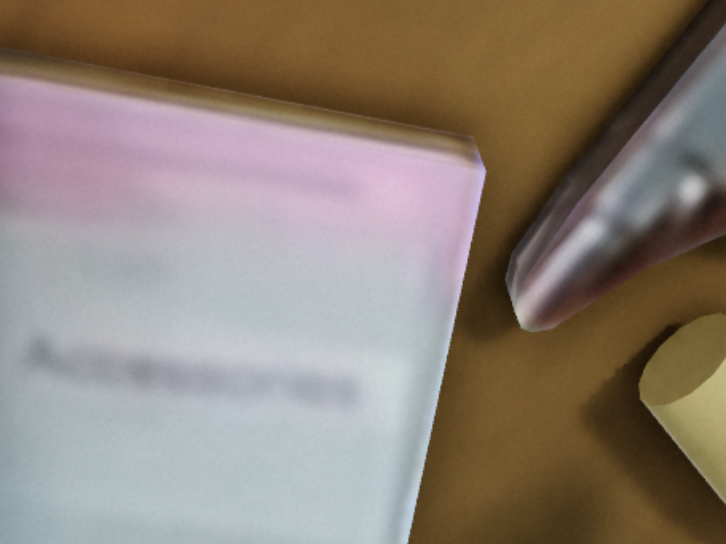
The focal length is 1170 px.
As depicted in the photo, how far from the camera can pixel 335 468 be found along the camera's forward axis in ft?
0.444

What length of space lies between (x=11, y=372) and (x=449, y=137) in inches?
2.26

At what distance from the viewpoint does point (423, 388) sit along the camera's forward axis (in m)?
0.132

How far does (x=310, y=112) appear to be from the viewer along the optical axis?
0.138 meters

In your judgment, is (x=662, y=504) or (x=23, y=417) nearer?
(x=23, y=417)

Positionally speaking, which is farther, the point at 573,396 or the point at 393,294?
the point at 573,396

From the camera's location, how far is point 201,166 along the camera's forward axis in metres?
0.125

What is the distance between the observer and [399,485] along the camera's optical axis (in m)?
0.136

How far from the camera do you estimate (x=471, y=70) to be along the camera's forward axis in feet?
0.461

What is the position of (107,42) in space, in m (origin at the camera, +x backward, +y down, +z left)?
(-0.140, -0.028, 0.031)

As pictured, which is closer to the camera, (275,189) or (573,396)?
(275,189)

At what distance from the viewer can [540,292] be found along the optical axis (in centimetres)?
13.6

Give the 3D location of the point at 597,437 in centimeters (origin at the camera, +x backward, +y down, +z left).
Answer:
(-15.5, 2.2, -3.1)

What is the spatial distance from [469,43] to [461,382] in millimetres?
43

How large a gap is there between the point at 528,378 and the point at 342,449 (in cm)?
3.0

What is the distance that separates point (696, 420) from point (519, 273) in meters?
0.026

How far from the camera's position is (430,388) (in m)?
0.132

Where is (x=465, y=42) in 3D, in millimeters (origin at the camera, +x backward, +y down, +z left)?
(-139, -27, -12)

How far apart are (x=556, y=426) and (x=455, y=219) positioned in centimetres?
4.1

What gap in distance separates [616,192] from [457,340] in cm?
3.0

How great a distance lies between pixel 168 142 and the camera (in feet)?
0.407
